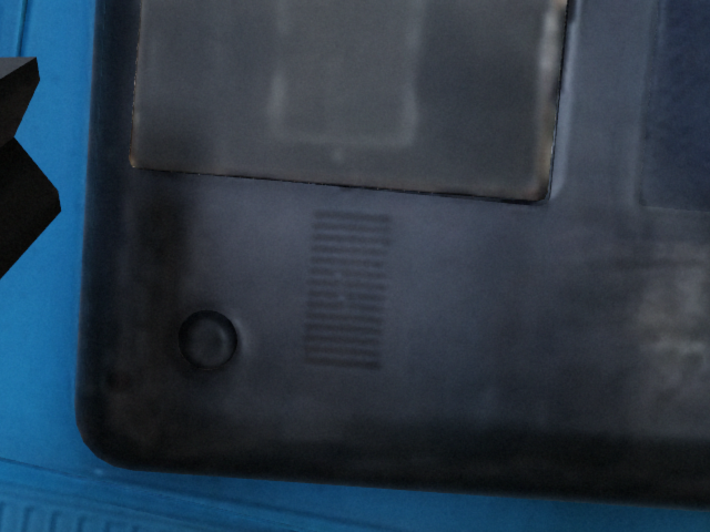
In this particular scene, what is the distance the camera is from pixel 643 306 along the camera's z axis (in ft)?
0.58

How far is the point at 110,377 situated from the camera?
18.4cm

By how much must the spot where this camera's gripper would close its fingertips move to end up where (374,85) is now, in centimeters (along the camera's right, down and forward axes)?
(-0.3, -1.1, 4.5)

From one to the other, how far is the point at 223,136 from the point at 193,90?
0.41 inches

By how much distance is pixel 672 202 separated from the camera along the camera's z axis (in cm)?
17.5

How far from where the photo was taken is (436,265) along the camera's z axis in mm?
178

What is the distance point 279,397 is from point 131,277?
0.123ft

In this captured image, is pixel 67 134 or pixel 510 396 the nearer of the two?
pixel 510 396

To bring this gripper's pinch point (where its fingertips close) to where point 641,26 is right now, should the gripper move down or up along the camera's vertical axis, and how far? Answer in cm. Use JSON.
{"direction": "up", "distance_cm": 2.2}

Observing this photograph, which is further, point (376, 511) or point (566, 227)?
point (376, 511)

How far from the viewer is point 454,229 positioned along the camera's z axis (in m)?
0.18

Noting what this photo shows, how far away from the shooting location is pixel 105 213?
182 millimetres

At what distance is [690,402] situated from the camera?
178mm

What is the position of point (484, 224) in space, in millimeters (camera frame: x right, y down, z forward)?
(25, -8, 177)

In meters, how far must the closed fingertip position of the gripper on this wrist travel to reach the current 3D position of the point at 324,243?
0.06

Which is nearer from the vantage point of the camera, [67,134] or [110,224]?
[110,224]

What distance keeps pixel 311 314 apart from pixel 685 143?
0.258 feet

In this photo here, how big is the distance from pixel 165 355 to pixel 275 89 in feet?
0.18

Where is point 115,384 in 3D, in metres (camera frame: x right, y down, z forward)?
(-0.048, 0.024, 0.183)

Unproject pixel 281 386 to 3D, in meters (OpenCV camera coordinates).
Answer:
(-0.015, 0.024, 0.182)

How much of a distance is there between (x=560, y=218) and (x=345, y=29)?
55mm

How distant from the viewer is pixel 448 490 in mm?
187

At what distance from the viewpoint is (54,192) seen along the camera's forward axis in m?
0.12

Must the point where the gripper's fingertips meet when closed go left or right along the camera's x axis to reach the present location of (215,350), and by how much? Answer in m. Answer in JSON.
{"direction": "left", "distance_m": 0.034}
